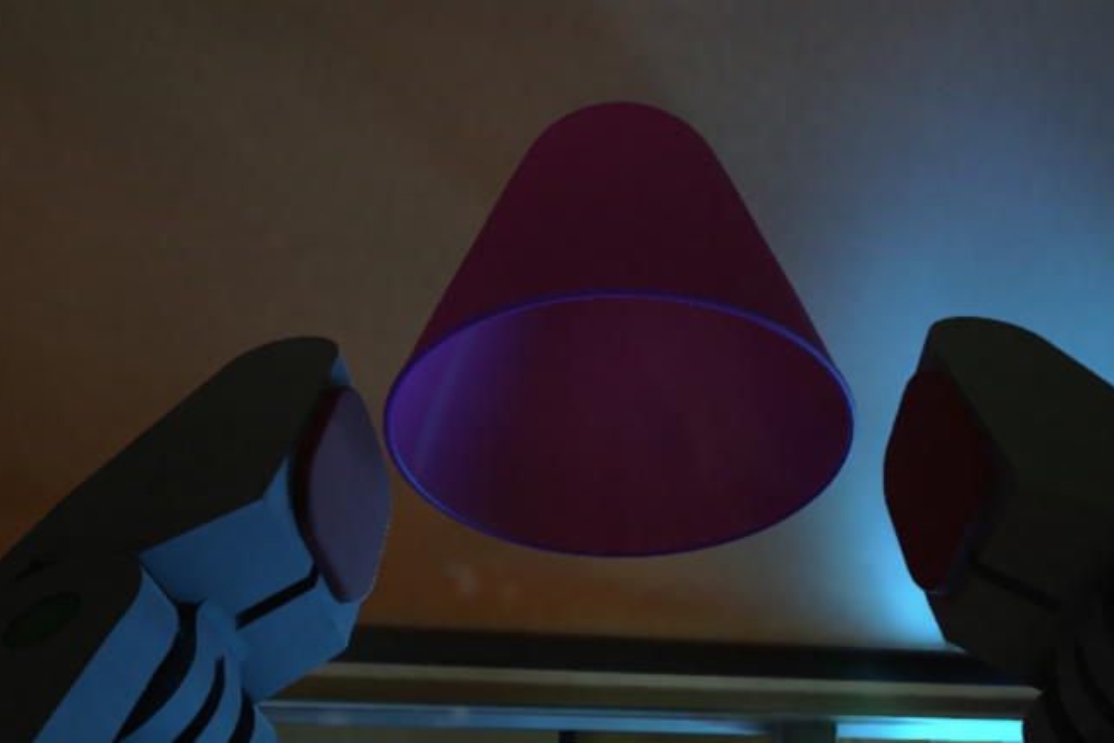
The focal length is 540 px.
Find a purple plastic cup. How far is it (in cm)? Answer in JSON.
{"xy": [626, 406], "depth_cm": 14.5}
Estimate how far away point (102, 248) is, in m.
0.163
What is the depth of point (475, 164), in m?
0.143
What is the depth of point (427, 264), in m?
0.168
